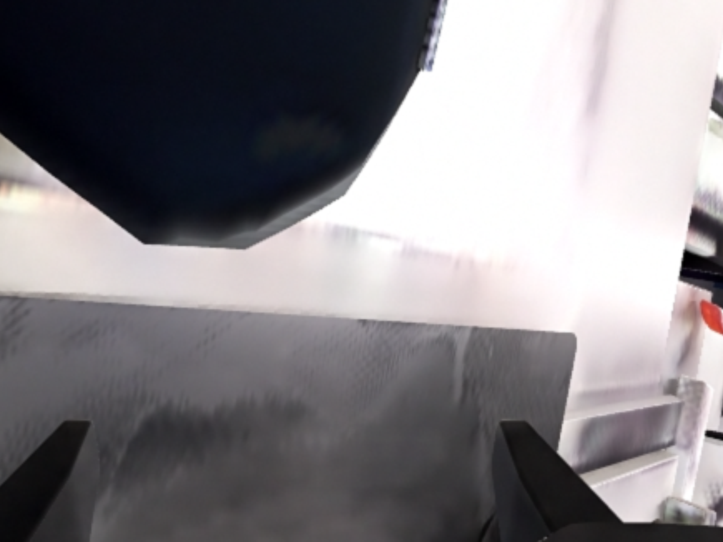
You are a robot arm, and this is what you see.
Assess if pixel (240,73) is at a larger distance from the camera than pixel (293,359). no
How far into the scene is pixel (314,469), counting from the camera in cm? 37.2
Please report the distance between the lens and pixel (366,356). In cm, please. 38.9
Of pixel (147,311) and pixel (65,93), which is a longer way from the camera? pixel (147,311)
